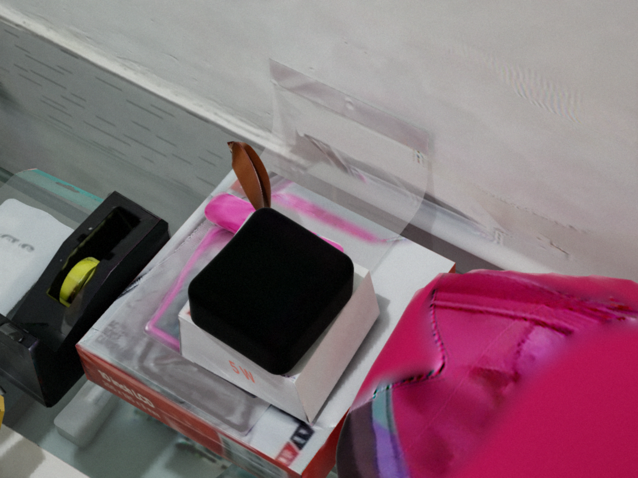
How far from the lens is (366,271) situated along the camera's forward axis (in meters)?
1.041

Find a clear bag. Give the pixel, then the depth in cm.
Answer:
[311,152], 116.8 cm

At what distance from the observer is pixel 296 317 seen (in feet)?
3.179

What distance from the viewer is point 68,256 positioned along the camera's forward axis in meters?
1.116

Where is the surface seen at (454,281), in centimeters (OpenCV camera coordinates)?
(9.0, 2.8, 99.6)

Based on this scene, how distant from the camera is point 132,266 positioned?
1116 millimetres

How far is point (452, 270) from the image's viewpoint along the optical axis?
1.110 m

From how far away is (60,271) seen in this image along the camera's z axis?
1.115 m

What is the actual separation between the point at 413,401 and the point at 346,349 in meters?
0.078

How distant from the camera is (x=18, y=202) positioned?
1.236 metres

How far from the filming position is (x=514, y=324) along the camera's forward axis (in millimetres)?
970

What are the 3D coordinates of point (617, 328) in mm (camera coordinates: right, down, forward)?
(190, 57, 958)

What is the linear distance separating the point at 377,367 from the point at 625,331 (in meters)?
0.168

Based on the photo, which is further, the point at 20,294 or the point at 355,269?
the point at 20,294

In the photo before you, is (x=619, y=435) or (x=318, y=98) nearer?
(x=619, y=435)

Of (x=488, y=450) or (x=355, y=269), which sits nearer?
(x=488, y=450)

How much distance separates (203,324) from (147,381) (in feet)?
0.286

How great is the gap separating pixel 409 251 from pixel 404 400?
160 mm

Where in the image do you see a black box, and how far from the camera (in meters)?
(294, 280), 0.985 meters
